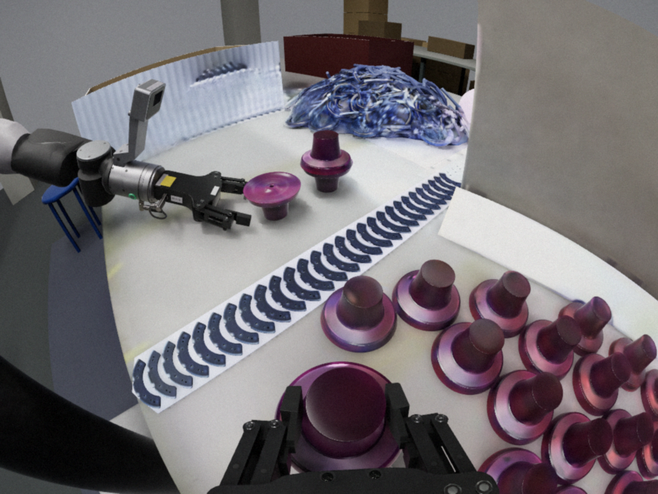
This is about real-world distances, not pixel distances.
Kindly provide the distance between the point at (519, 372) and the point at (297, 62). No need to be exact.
Approximately 142 cm.

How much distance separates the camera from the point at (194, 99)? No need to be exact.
Approximately 58 cm.

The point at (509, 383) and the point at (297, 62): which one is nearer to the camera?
The point at (509, 383).

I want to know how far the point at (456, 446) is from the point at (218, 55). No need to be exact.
Approximately 79 cm.

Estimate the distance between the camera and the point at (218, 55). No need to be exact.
Approximately 56 cm.

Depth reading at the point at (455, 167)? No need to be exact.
Approximately 51 cm.

